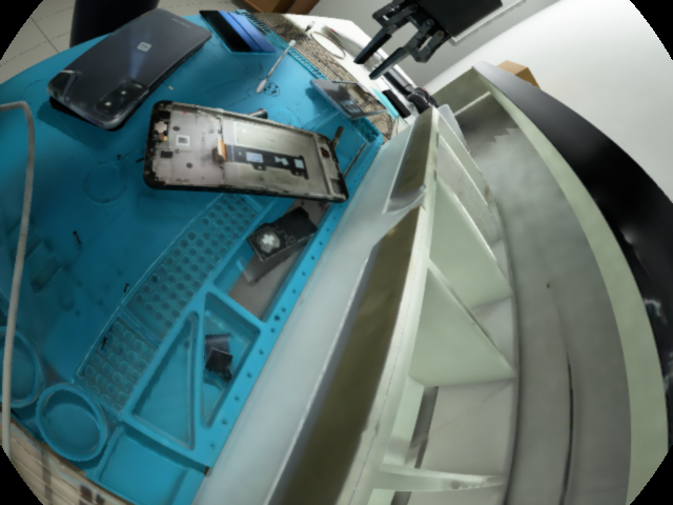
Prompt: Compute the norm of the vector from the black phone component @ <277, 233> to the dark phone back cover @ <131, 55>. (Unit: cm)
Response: Around 19.3 cm

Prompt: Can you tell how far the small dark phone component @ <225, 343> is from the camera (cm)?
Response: Around 13.3 cm

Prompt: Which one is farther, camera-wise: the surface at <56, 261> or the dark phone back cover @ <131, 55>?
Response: The dark phone back cover @ <131, 55>

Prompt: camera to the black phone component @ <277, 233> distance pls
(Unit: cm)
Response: Around 17.3 cm

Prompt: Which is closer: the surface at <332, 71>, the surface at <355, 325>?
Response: The surface at <355, 325>

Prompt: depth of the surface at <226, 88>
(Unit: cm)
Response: Around 19.9 cm

